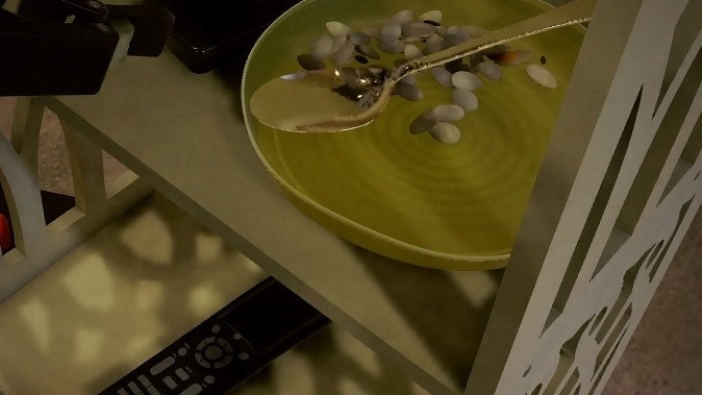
depth of the seed near (415, 29): 55.2 centimetres
distance camera to the point at (67, 181): 153.6 centimetres
depth diff the point at (655, 359) - the point at (159, 49): 94.8 centimetres
depth reading for the small greyish ovals near (443, 129): 51.0 centimetres
deeper object, the point at (64, 110) vs the point at (32, 280): the point at (32, 280)
distance the metal spoon near (328, 99) to the seed near (415, 29): 6.6 centimetres
viewer distance to the metal spoon near (328, 99): 52.0 centimetres
